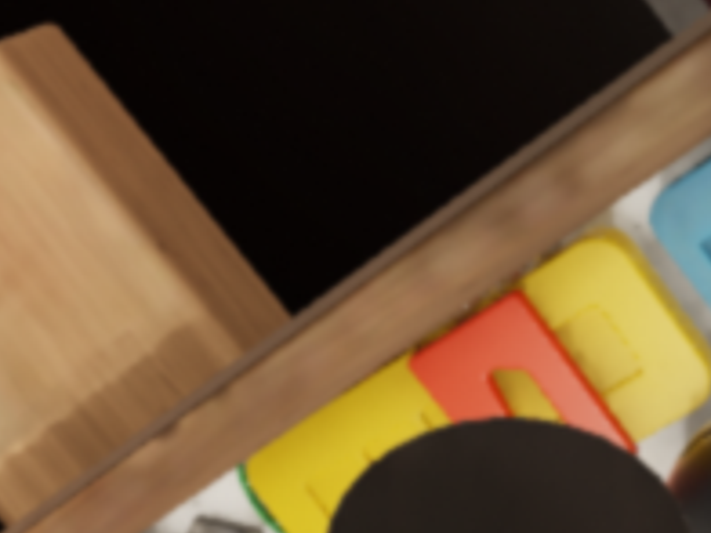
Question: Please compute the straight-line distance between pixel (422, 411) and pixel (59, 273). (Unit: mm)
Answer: Roughly 84 mm

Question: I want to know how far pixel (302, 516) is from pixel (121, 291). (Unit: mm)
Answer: Roughly 58 mm

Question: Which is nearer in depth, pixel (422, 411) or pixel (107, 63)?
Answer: Pixel (422, 411)

